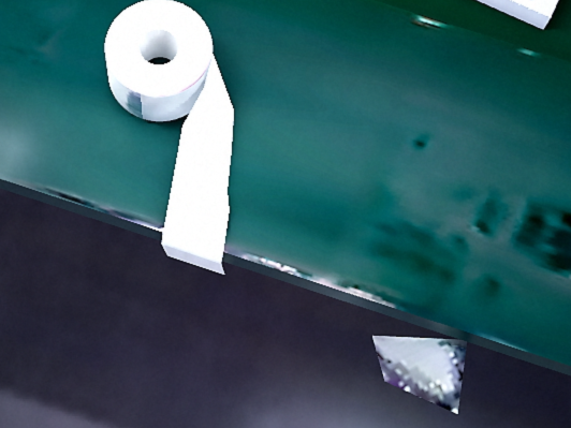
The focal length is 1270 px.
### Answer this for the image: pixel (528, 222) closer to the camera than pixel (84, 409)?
yes

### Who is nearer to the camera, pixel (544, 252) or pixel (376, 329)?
pixel (544, 252)

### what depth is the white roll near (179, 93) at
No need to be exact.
approximately 1.3 metres

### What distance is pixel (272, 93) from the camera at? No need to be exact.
approximately 1.3 metres

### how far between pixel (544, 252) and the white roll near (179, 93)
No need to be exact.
approximately 0.4 metres

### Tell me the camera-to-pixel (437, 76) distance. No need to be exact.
approximately 1.4 metres

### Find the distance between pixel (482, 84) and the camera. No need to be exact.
approximately 1.4 metres

